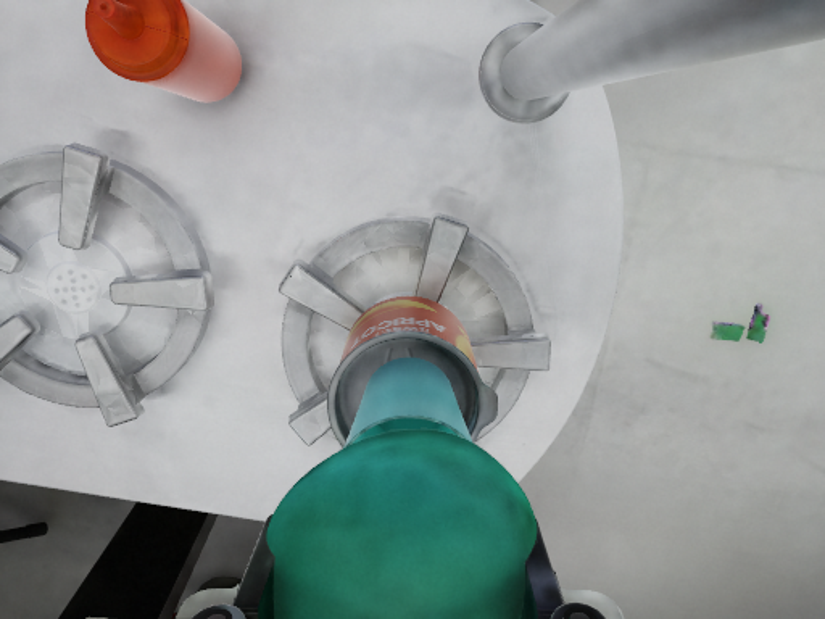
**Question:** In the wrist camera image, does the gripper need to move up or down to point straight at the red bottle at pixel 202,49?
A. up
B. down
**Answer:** A

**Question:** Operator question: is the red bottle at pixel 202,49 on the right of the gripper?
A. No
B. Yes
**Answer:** A

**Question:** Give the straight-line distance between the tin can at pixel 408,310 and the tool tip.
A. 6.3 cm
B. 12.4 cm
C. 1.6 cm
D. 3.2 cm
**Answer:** B

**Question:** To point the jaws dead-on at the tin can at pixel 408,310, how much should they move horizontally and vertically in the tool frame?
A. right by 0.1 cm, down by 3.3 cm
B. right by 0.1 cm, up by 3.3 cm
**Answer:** B

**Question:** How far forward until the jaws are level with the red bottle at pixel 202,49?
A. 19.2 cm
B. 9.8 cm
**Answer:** B

